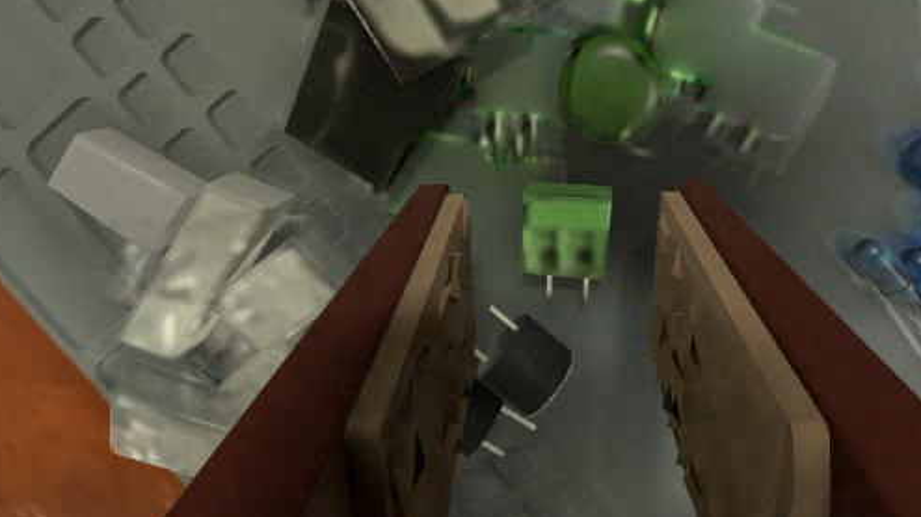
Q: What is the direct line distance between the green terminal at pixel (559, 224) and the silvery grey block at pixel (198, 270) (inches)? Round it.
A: 2 inches
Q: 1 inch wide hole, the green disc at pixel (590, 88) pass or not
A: yes
